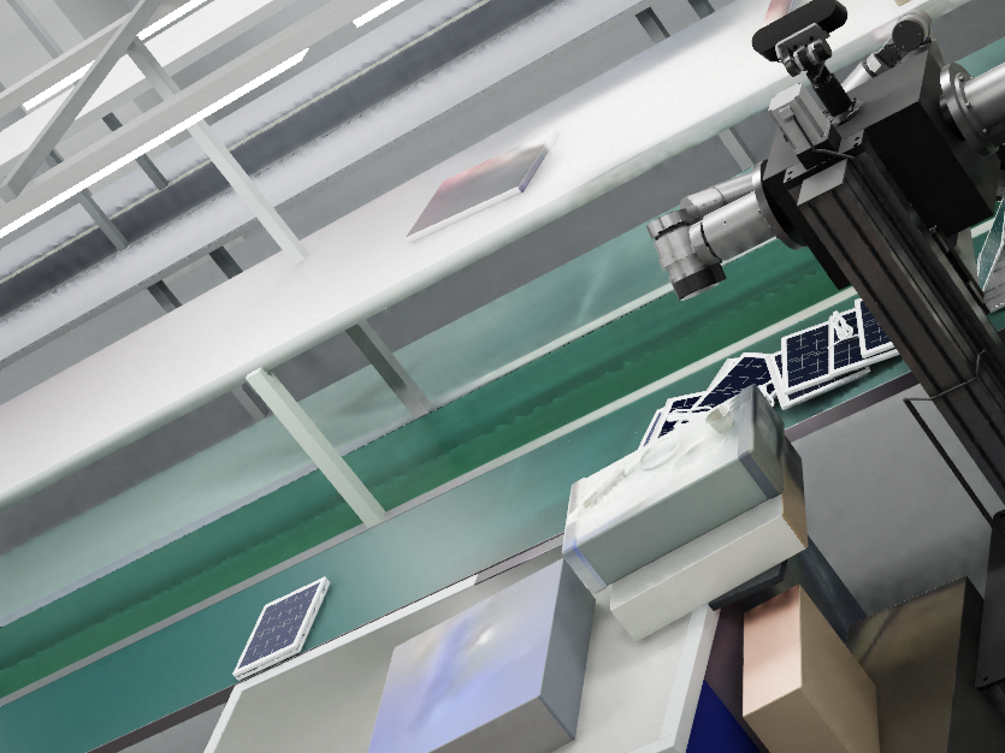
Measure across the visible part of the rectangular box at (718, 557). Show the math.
Actual size ≈ 37.8 cm
Endpoints: (629, 634), (803, 485)
Apparent size = sqrt((803 - 629)^2 + (634 - 485)^2) = 229 px
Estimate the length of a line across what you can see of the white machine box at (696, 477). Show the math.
Actual size ≈ 42.1 cm
Endpoints: (562, 552), (784, 429)
Apparent size = sqrt((784 - 562)^2 + (552 - 429)^2) = 254 px
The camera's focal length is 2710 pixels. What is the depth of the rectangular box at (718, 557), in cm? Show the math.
Distance from the camera = focal length * actual size / apparent size = 2710 * 37.8 / 229 = 447.3 cm
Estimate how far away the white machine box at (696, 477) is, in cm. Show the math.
Distance from the camera = focal length * actual size / apparent size = 2710 * 42.1 / 254 = 449.2 cm
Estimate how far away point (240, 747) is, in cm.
503.5
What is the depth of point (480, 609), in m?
4.623
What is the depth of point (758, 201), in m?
4.323
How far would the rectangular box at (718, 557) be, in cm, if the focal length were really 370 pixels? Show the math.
Distance from the camera = focal length * actual size / apparent size = 370 * 37.8 / 229 = 61.1 cm
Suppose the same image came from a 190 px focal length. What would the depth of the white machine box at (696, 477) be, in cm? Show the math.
Distance from the camera = focal length * actual size / apparent size = 190 * 42.1 / 254 = 31.5 cm
